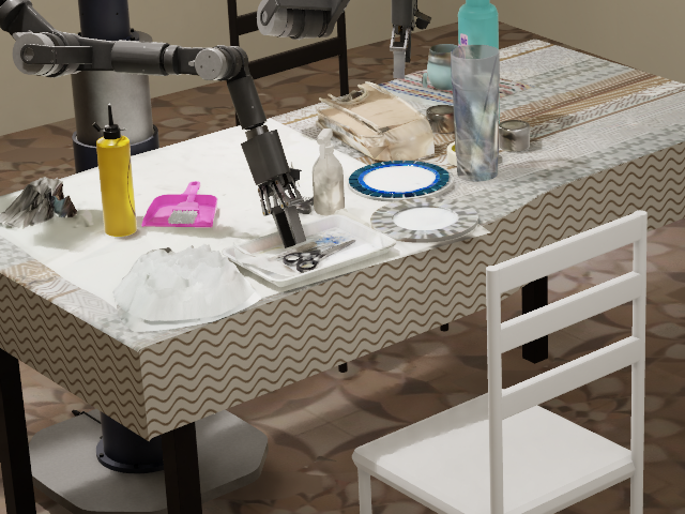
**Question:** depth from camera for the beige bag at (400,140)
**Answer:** 414 cm

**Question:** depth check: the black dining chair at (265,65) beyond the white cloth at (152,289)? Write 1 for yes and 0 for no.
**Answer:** 1

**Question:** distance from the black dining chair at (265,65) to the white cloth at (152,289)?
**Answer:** 161 cm

